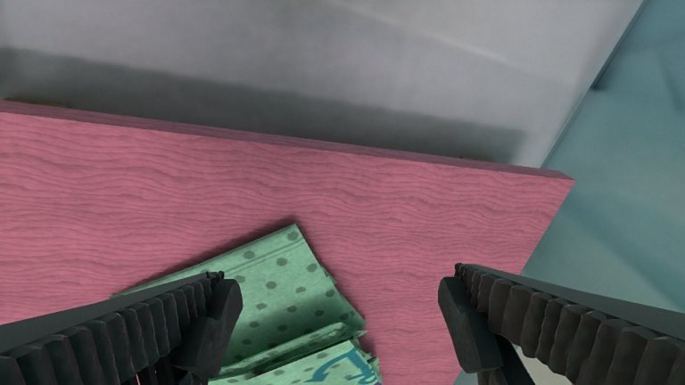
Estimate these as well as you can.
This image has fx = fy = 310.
The spot at (x=166, y=297) vs the spot at (x=423, y=249): is the first one nearer the camera?
[1] Yes
[2] No
[1]

The spot at (x=117, y=238) vs the spot at (x=9, y=128): is the first one nearer the camera?
[1] No
[2] Yes
[1]

The spot at (x=190, y=256) vs the spot at (x=273, y=118): is the first one nearer the camera?
[1] Yes
[2] No
[1]

What is the depth value of the spot at (x=48, y=150)?
[1] 7.4 in
[2] 3.6 in
[1]

How far is the spot at (x=117, y=238) to the spot at (x=423, y=249)?
[1] 9.6 in
[2] 22.6 in
[3] 14.7 in
[4] 34.7 in
[1]

how far apart the spot at (x=48, y=150) and the spot at (x=273, y=118)
[1] 4.3 in
[2] 8.8 in
[3] 12.5 in
[4] 6.2 in
[4]

Calculate the distance from the spot at (x=9, y=128) to the spot at (x=190, y=256).
[1] 1.3 in
[2] 2.5 in
[3] 5.1 in
[3]

